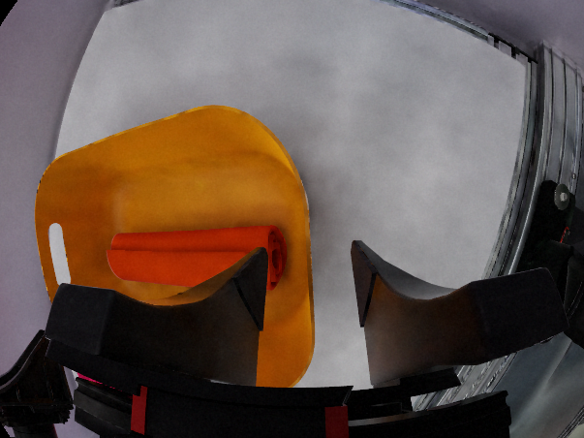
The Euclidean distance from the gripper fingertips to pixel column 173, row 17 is 376 millimeters.
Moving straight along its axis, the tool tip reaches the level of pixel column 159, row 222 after 97 millimeters.
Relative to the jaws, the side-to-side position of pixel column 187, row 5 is 169 millimeters left.
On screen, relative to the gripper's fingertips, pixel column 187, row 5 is higher.
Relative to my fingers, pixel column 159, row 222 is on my left.
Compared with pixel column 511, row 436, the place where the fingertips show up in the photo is higher.
